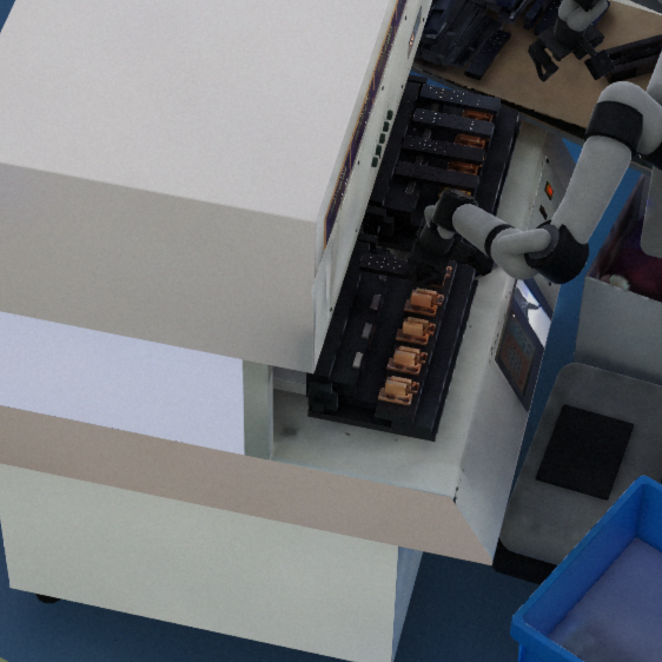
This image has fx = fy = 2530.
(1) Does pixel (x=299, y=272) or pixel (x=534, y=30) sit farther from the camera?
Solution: pixel (x=534, y=30)
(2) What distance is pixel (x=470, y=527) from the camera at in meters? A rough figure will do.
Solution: 4.4 m
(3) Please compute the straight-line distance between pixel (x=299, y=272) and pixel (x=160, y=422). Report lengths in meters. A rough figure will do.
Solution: 0.5 m
